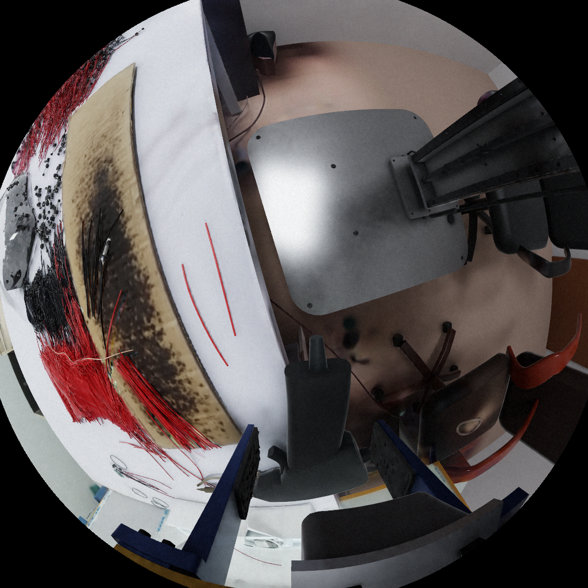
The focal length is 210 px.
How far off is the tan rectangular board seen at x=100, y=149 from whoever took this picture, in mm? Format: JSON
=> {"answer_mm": 103}
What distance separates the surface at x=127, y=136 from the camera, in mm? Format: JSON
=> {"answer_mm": 102}
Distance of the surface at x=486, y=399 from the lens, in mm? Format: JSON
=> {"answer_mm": 478}
